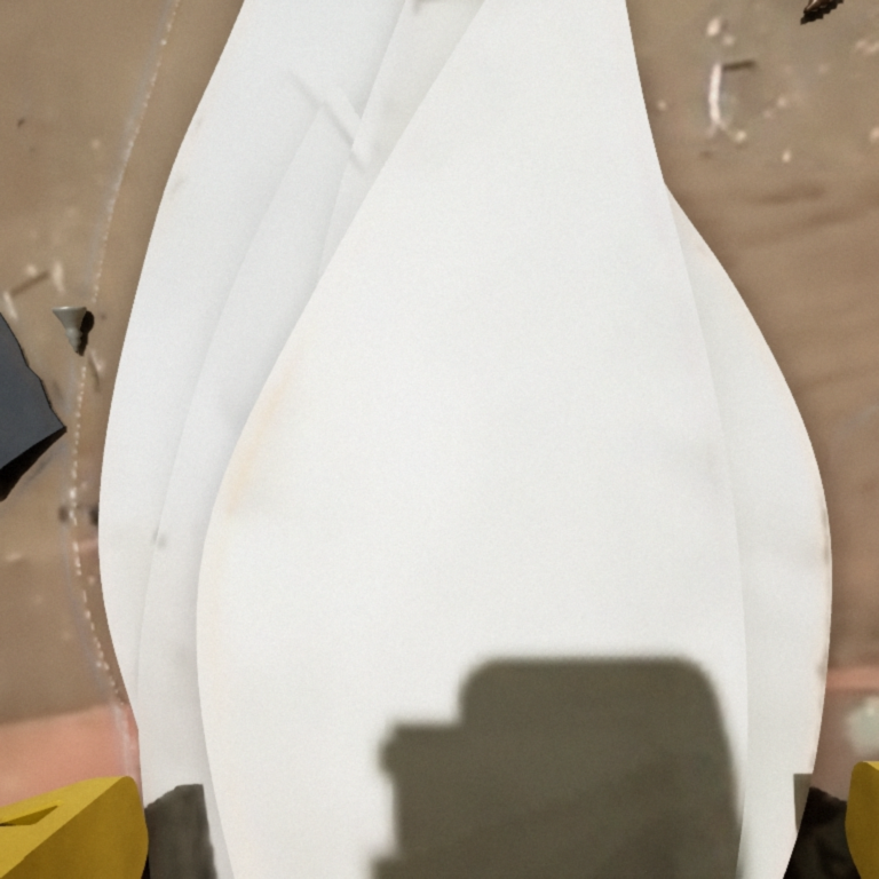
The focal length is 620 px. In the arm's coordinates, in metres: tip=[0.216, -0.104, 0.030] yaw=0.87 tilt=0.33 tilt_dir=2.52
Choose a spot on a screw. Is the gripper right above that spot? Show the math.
Screw: at (73, 325)
Where the gripper would land: (487, 746)
Offset right in the image: about -0.077 m
Offset up in the image: about 0.076 m
Image right, in the arm's axes = (cos(yaw), sin(yaw)) = (cos(0.87), sin(0.87)) = (0.645, 0.764)
Image up, in the arm's axes = (-sin(yaw), cos(yaw)) = (-0.764, 0.645)
Move = offset right * image right + offset up * image up = -0.077 * (0.645, 0.764) + 0.076 * (-0.764, 0.645) = (-0.108, -0.010) m
Target = tip + move = (0.216, -0.104) + (-0.108, -0.010) = (0.108, -0.114) m
Distance to move = sqrt((-0.108)^2 + (-0.010)^2) = 0.108 m
Lined up (within 0.02 m)? 0.108 >= 0.02, so no
